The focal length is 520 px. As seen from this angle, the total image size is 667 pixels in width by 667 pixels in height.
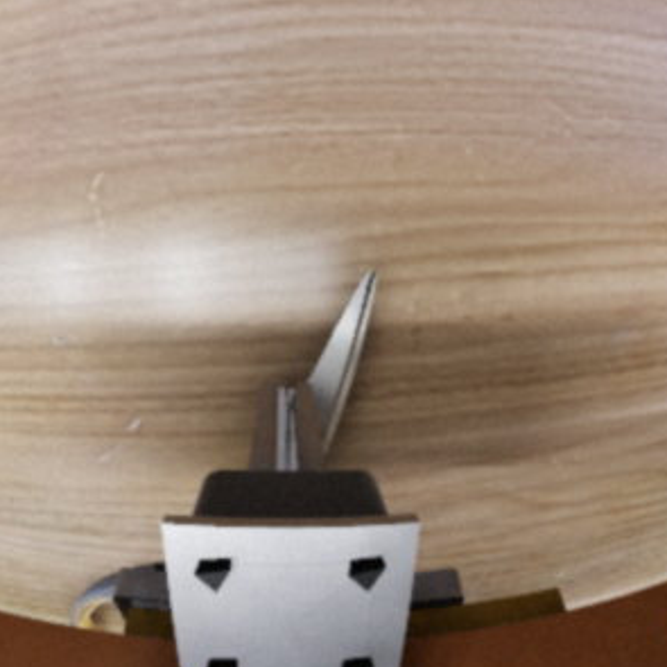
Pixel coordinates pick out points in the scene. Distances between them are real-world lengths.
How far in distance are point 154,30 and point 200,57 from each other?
0.016m

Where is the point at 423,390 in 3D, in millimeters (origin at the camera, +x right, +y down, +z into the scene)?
(28, 18, 162)

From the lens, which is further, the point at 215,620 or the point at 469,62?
the point at 469,62

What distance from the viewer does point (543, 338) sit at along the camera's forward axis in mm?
161

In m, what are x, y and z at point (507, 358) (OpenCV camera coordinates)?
(0.056, 0.009, 0.162)

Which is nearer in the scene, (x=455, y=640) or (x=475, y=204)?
(x=455, y=640)

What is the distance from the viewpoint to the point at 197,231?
0.139m

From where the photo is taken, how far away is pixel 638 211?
150 millimetres

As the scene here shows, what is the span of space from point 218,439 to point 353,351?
0.172 ft

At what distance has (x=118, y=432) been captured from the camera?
15.8cm

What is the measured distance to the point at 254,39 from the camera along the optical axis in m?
0.123

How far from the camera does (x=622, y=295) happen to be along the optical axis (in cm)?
15.9

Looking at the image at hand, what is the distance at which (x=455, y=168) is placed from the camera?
140 millimetres

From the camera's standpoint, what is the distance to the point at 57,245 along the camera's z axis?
13.6cm

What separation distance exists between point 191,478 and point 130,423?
2.7 centimetres

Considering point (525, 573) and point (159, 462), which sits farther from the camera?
point (525, 573)

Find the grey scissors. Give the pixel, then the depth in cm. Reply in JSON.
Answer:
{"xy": [328, 378], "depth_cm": 15.0}

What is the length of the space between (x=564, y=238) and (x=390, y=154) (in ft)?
0.201
